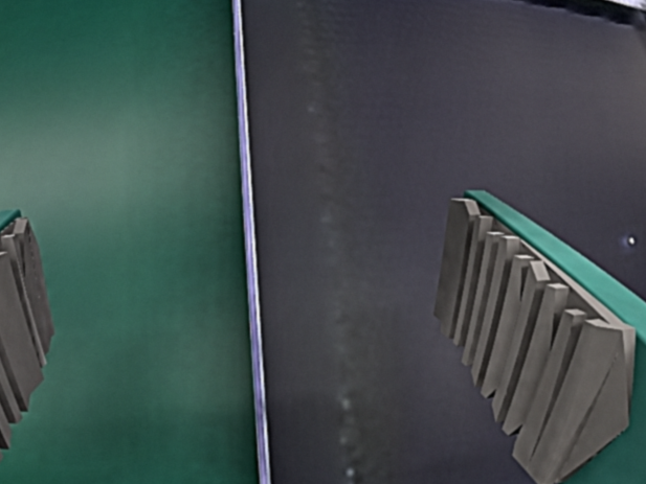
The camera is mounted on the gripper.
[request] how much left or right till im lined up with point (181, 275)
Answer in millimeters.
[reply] Left by 23 mm
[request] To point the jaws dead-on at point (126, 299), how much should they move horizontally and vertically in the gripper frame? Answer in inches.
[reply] Left by 1.8 in, down by 2.3 in
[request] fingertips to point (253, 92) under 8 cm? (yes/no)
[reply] No
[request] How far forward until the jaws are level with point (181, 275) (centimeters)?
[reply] 9.8 cm
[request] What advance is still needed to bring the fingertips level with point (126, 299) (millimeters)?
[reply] 92 mm
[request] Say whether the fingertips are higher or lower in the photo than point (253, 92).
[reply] Lower
